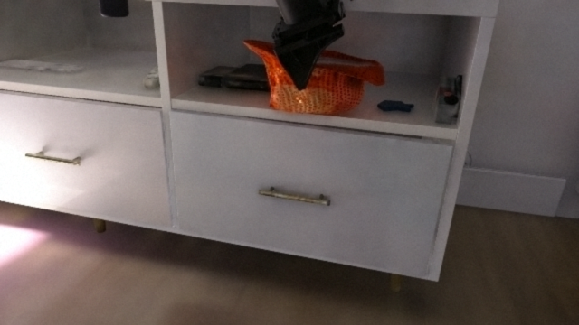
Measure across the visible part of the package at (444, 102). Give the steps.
Real size ≈ 8.3 cm
Edge pixels: (439, 122), (452, 77)
Size in pixels = sqrt((452 - 439)^2 + (122 - 77)^2) = 47 px
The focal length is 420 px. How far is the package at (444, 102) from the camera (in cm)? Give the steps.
Depth = focal length * real size / size in pixels = 420 * 8.3 / 47 = 74.2 cm
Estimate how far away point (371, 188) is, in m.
0.74
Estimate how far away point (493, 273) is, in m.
0.98
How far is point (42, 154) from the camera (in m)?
0.92
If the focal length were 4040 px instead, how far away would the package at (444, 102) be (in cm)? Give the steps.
Depth = focal length * real size / size in pixels = 4040 * 8.3 / 47 = 713.4 cm
